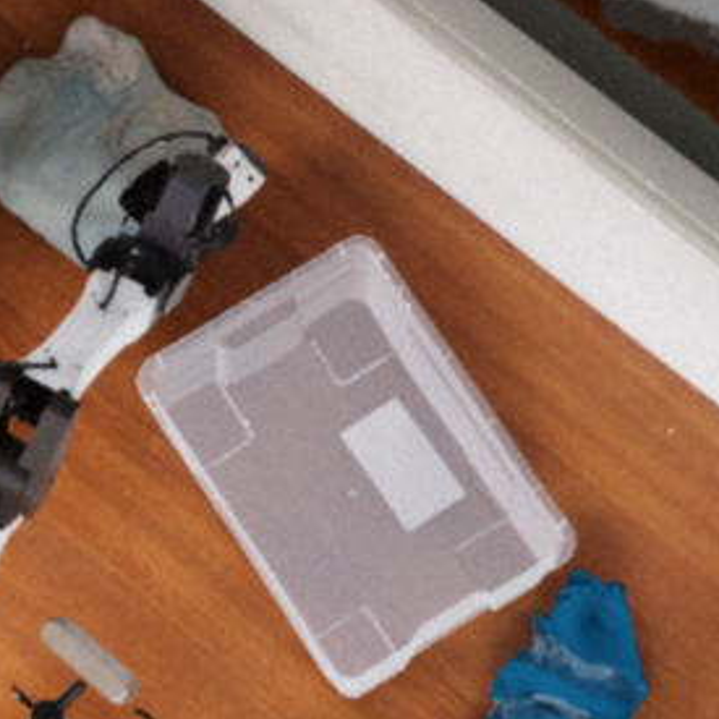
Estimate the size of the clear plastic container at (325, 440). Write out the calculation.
Physical size: about 38.0 cm
Edges: (249, 298), (462, 623)
Size in the image = sqrt((462 - 249)^2 + (623 - 298)^2) = 389 px
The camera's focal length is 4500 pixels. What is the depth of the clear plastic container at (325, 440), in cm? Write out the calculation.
Depth = focal length * physical size / size in the image = 4500 * 38.0 / 389 = 439.6 cm
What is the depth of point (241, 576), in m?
4.432
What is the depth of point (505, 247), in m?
4.558
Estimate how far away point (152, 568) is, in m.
4.429
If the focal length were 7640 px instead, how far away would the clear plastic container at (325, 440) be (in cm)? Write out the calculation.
Depth = focal length * physical size / size in the image = 7640 * 38.0 / 389 = 746.3 cm
